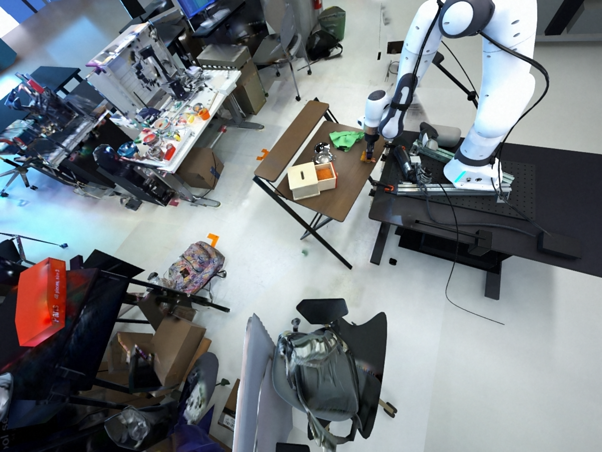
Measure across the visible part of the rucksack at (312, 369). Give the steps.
True size ≈ 49.9 cm
Edge pixels: (283, 331), (357, 428)
Size in the image = sqrt((357 - 283)^2 + (428 - 331)^2) = 122 px
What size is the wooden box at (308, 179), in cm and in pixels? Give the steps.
True size ≈ 27.5 cm
Edge pixels: (289, 184), (338, 173)
Size in the image = sqrt((338 - 289)^2 + (184 - 173)^2) = 50 px
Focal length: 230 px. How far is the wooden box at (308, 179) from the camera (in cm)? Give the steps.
Depth = focal length * true size / size in the image = 230 * 27.5 / 50 = 126.5 cm
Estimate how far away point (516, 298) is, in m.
1.469
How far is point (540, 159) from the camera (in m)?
1.071
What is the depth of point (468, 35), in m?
0.608
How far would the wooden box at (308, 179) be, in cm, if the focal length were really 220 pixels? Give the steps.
Depth = focal length * true size / size in the image = 220 * 27.5 / 50 = 121.0 cm
